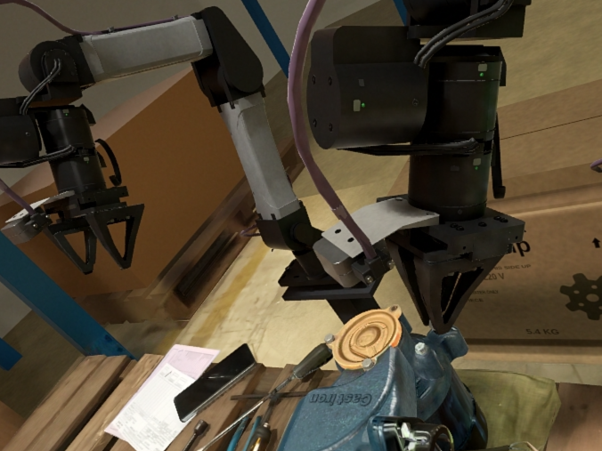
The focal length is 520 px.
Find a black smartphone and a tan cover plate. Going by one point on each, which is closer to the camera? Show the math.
Black smartphone: at (223, 378), depth ≈ 91.9 cm
Tan cover plate: at (376, 323), depth ≈ 52.9 cm
Depths: 52.9 < 91.9
Closer: tan cover plate
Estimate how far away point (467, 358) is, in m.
1.064
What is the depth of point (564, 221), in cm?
75.1
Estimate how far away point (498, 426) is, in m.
0.592
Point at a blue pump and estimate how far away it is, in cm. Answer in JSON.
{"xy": [438, 435], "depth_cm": 40.1}
